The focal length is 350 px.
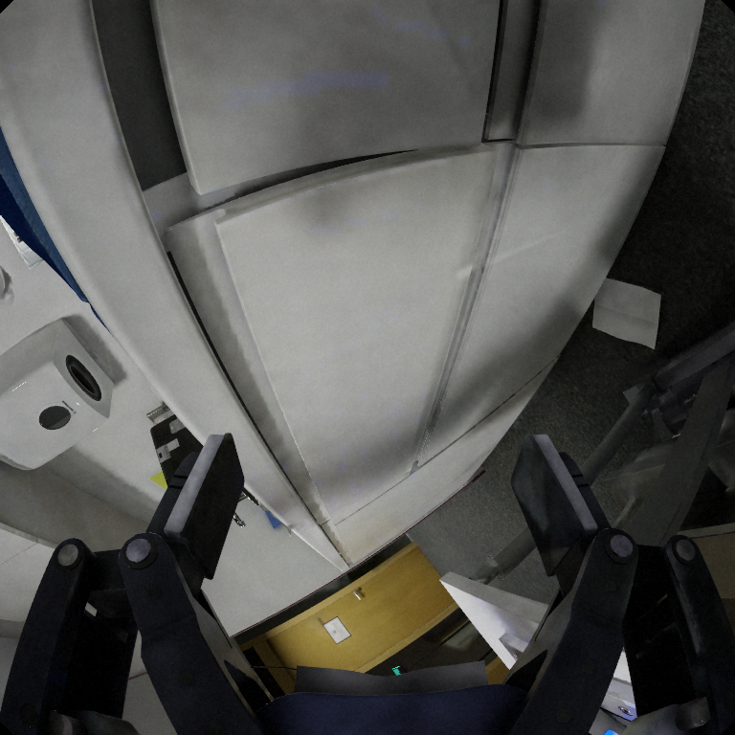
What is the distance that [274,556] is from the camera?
147.9 cm

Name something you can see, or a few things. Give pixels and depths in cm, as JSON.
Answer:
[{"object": "cabinet door", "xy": [379, 514], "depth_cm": 79.9}, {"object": "paper towel", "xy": [636, 316], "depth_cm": 69.0}]

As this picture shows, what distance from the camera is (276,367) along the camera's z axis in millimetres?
210

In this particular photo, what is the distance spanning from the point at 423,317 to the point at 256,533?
1.641m

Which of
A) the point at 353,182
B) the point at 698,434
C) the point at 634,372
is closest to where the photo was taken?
the point at 353,182

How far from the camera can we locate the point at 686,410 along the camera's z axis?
0.597 m

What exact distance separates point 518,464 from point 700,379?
2.707 ft

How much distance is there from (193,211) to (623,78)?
387 mm

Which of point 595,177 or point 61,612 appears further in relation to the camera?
point 595,177

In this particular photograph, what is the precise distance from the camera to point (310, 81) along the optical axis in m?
0.104

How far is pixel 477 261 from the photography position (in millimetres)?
293

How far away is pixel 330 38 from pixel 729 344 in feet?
2.591

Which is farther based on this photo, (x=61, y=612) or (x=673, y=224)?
(x=673, y=224)

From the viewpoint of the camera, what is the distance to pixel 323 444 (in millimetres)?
328

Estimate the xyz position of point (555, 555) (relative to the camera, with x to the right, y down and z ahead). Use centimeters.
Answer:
(4.7, 4.7, 7.1)

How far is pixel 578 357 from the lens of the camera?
0.930 m

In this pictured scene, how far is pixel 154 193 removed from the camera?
11.4 cm

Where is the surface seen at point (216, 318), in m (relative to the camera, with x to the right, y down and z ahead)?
(-0.080, -0.026, 0.174)
